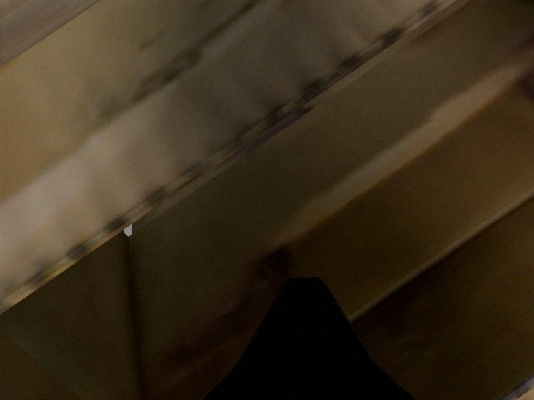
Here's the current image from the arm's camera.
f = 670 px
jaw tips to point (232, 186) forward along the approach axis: 157 millimetres
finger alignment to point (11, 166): left 52 millimetres, up 19 millimetres
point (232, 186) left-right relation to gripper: left
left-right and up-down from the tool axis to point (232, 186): left 29 millimetres, down 72 millimetres
